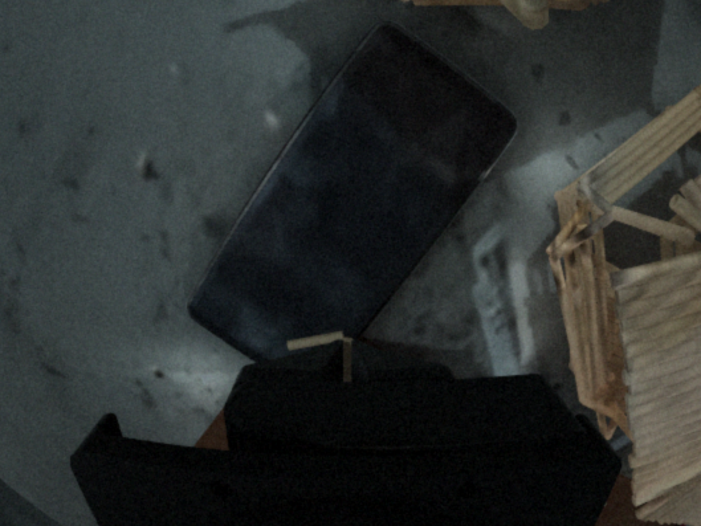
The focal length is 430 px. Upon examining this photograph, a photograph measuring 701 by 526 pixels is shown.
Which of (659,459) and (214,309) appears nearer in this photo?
(659,459)

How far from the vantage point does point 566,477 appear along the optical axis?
6.1 cm

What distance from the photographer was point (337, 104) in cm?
17.1

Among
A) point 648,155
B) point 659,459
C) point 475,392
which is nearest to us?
point 475,392

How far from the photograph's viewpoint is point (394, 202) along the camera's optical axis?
0.18 meters

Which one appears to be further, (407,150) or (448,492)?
(407,150)

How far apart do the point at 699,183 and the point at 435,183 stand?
4.29 inches

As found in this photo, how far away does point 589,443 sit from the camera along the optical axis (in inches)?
2.50

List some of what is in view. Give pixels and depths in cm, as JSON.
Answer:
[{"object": "black phone", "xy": [419, 158], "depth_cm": 17.7}]

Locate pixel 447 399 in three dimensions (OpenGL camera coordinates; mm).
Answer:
(19, -28, -82)

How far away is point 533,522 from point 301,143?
0.16 meters

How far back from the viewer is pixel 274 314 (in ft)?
0.65

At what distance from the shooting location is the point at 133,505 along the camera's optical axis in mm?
64

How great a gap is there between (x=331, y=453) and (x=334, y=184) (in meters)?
0.13

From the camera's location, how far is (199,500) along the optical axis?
6.2 cm

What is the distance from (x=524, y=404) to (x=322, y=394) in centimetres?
4.0

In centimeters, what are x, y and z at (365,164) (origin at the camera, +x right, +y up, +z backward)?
(0.6, 4.2, -17.8)

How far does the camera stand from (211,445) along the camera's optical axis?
23.3 centimetres
